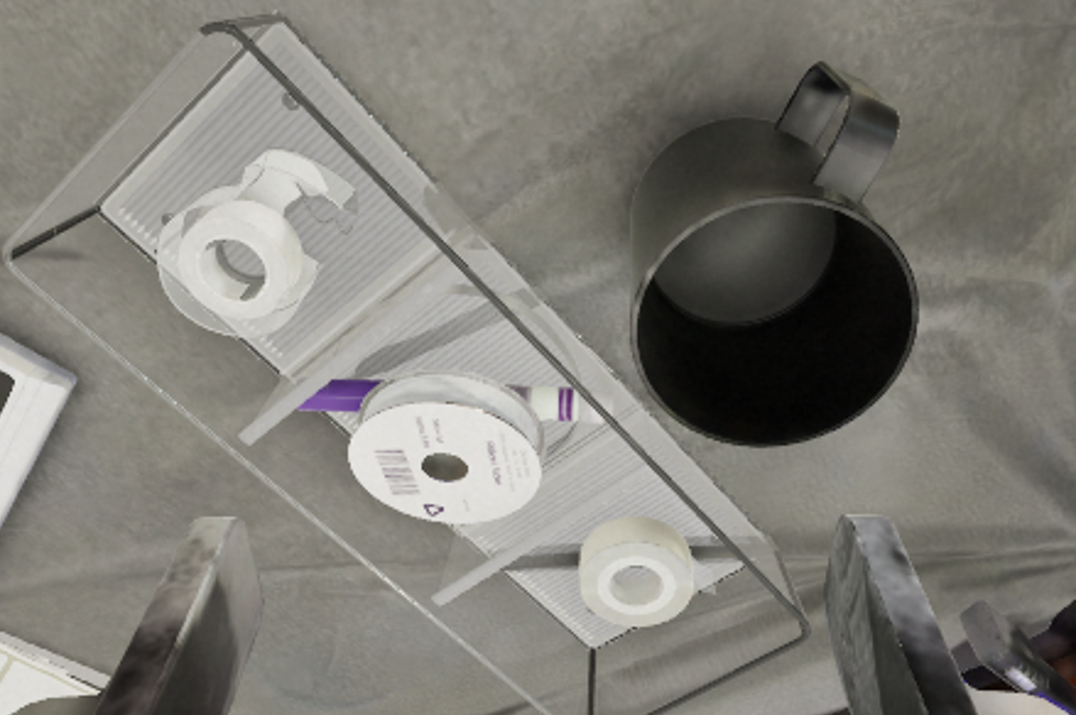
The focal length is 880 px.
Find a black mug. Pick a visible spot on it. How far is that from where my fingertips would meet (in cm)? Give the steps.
Where the fingertips would meet: at (541, 506), depth ≈ 14.2 cm
Black mug: at (800, 270), depth ≈ 32.1 cm
Ahead = object depth − fingertip depth = 32.1 − 14.2 = 17.9 cm
Right of the fingertips ≈ 9.1 cm
Down from the fingertips ≈ -5.4 cm
Distance = √(ahead² + right² + down²) = √(17.9² + 9.1² + (-5.4)²) = 20.8 cm
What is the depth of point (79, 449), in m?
0.422
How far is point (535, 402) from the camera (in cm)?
37.5
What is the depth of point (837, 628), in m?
0.128
